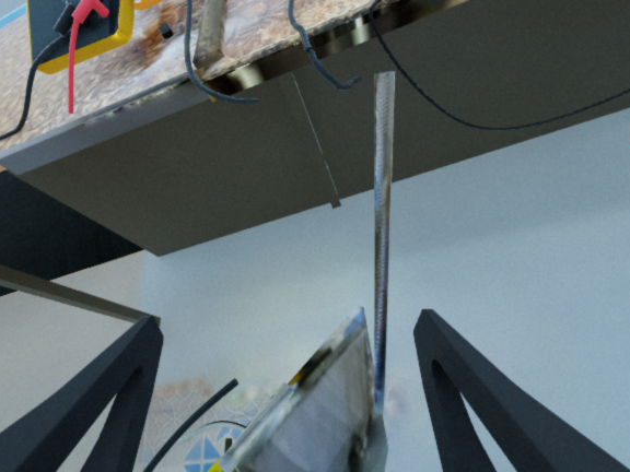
**Question:** Estimate how far from the lens the yellow multimeter seen at [48, 18] is. Roughly is fine.
**Answer:** 35 centimetres

**Question:** Does the black cord seen at [319, 65] fall at a range of less than 50 centimetres from the camera?
**Answer:** yes

**Question:** The point at [489, 413] further away than the point at [435, 392]?
**Answer:** no

